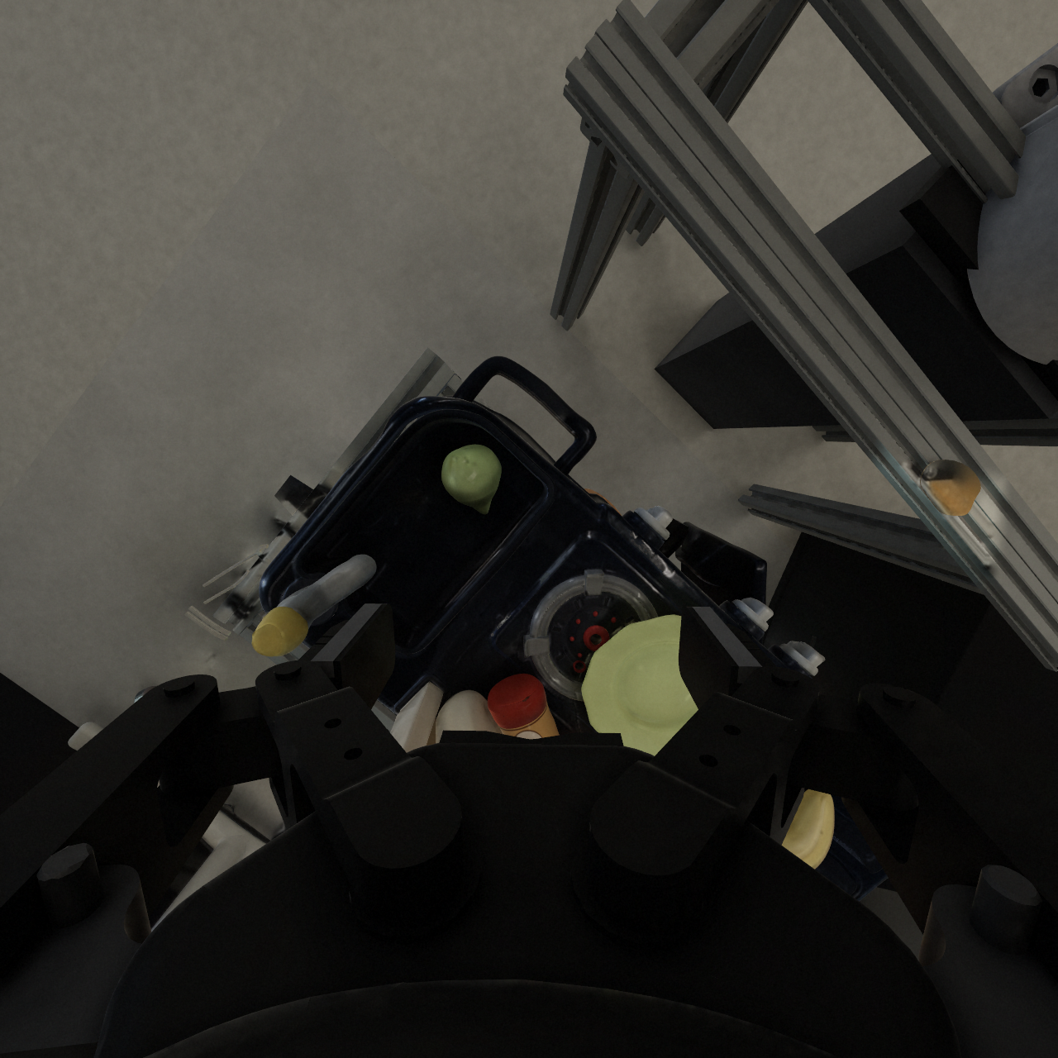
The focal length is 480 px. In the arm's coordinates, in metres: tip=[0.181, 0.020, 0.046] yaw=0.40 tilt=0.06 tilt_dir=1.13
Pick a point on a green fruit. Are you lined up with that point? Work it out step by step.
Green fruit: at (464, 469)
Where the gripper would land: (529, 534)
Offset right in the picture ≈ -0.036 m
Offset up in the picture ≈ 0.040 m
Picture right, in the arm's axes = (cos(yaw), sin(yaw)) = (cos(0.40), sin(0.40)) = (0.921, 0.389)
Picture up, in the arm's axes = (-sin(yaw), cos(yaw)) = (-0.389, 0.921)
Move = offset right · picture right + offset up · picture up = -0.036 · (0.921, 0.389) + 0.040 · (-0.389, 0.921) = (-0.049, 0.023) m
Target = tip + move = (0.181, 0.020) + (-0.049, 0.023) = (0.132, 0.043) m
Distance to move = √((-0.049)² + 0.023²) = 0.054 m
Lined up (within 0.02 m)? 0.054 ≥ 0.02, so no
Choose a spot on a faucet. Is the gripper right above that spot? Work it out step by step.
Faucet: at (296, 612)
Where the gripper would land: (529, 534)
Offset right in the picture ≈ -0.123 m
Offset up in the picture ≈ -0.032 m
Picture right, in the arm's axes = (cos(yaw), sin(yaw)) = (cos(0.40), sin(0.40)) = (0.921, 0.389)
Picture up, in the arm's axes = (-sin(yaw), cos(yaw)) = (-0.389, 0.921)
Move = offset right · picture right + offset up · picture up = -0.123 · (0.921, 0.389) + (-0.032) · (-0.389, 0.921) = (-0.101, -0.077) m
Target = tip + move = (0.181, 0.020) + (-0.101, -0.077) = (0.080, -0.057) m
Distance to move = √((-0.101)² + (-0.077)²) = 0.127 m
Lined up (within 0.02 m)? 0.127 ≥ 0.02, so no
